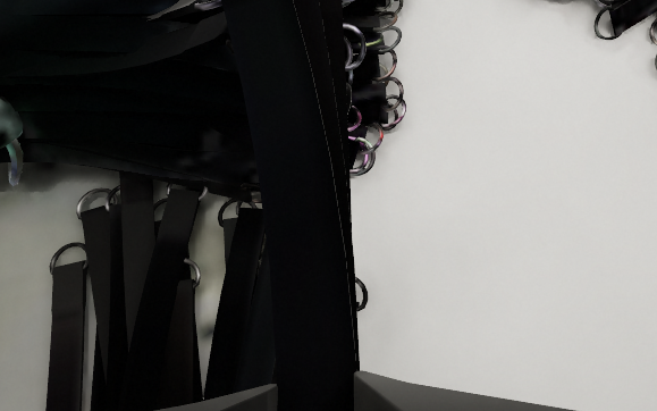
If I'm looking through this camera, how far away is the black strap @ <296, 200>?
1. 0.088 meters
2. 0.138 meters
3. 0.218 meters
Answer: 1
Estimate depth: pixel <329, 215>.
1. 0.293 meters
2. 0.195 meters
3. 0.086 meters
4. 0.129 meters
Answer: 3
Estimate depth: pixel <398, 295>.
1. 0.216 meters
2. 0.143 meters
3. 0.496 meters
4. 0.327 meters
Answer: 1
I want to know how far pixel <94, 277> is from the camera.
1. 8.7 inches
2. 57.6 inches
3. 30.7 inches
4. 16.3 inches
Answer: 1
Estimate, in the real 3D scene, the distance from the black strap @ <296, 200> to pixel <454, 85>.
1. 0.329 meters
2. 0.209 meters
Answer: 2
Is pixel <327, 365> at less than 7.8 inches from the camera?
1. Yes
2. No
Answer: 1
